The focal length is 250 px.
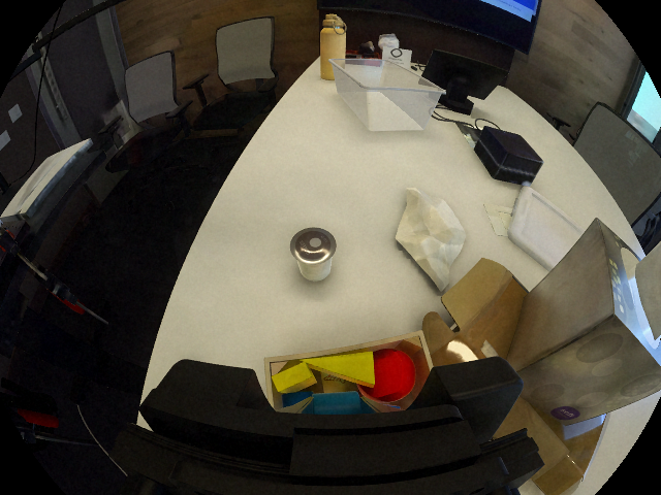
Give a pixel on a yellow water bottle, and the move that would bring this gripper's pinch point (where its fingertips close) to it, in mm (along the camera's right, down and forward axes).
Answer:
(335,44), offset (13, -793, 523)

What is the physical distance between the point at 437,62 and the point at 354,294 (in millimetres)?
729

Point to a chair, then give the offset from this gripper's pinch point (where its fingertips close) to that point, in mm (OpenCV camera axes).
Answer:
(241, 57), offset (-623, -1420, 1167)

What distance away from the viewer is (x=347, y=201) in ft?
1.22

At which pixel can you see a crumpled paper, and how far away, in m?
(439, 230), 0.317 m

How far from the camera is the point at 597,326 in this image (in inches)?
3.09

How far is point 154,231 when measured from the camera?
4.350ft

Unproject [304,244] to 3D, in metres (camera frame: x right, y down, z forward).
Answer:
(-0.028, -0.003, 0.264)

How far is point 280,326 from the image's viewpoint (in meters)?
0.26

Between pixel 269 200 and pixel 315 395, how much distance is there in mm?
301

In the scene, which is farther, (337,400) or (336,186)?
(336,186)

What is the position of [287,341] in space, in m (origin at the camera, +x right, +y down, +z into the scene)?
(-0.045, 0.099, 0.245)

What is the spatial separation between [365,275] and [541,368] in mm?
215

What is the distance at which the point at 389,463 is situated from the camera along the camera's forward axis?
26 mm

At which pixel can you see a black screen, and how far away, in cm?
(470, 70), 54.5 cm

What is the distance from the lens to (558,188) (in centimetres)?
43.5

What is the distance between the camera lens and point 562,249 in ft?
1.02

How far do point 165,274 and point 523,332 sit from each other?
144.1cm

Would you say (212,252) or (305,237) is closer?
(305,237)

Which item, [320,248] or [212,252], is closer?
[320,248]

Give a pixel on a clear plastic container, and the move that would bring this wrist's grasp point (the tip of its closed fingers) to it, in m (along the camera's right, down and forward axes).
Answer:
(383, 92), offset (0.104, -0.409, 0.291)

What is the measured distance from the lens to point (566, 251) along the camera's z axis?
31.0 cm
